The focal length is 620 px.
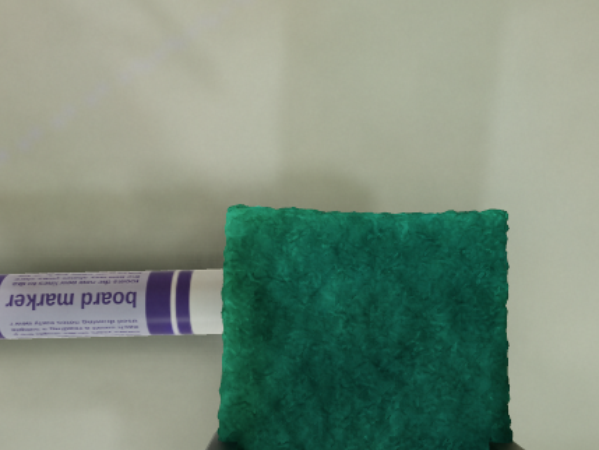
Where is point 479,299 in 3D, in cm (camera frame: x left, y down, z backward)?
(-3.6, 1.5, -12.3)

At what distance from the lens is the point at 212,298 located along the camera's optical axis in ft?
0.54

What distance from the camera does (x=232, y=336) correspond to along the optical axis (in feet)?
0.41

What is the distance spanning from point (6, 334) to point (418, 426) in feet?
0.37

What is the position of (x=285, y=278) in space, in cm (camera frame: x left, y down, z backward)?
(0.3, 1.1, -12.5)

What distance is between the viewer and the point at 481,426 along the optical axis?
0.12 meters

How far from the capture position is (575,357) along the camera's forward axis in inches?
7.18

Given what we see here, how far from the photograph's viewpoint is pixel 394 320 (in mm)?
124

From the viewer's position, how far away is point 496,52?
19.1 centimetres

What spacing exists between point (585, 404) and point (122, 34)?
178 millimetres

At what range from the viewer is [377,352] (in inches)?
4.83

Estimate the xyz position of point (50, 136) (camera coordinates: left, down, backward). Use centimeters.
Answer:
(7.6, -2.7, -18.8)

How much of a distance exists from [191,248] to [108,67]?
0.06 metres

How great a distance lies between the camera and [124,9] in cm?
19.2

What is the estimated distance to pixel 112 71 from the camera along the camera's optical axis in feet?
0.62

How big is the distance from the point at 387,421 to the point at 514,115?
111mm

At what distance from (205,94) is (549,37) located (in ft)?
0.35

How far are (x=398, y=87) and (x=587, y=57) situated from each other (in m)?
0.06
